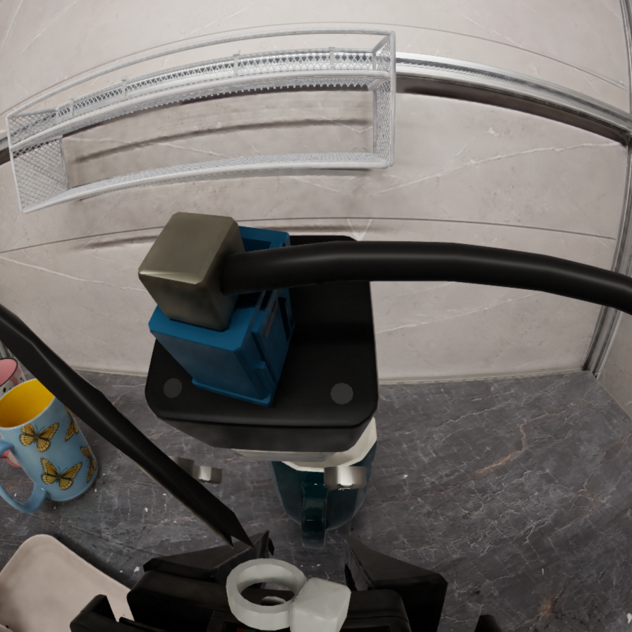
1. How far apart, point to point, are the spot at (93, 248) and the spot at (348, 426), in centimeters?
About 53.4 centimetres
2. What's the range from the camera to the blue mug at (50, 467), in centimeters?
About 23.2 centimetres
3. Distance to the spot at (529, 438) exceeds distance to the spot at (348, 426) by how much, in centimeters?
About 29.6 centimetres
4. Need the farther of the spot at (222, 460) and the spot at (484, 320) from the camera.
The spot at (484, 320)
5. Estimate the camera's range to the spot at (529, 21). (Unit: centimeters)
About 25.3 centimetres
6. Please give distance of the blue mug at (50, 467) from the spot at (484, 320). (Unit: centimeters)
About 57.4 centimetres
7. Tell me if the spot at (263, 114) is beyond 19 centimetres from the camera.
Yes
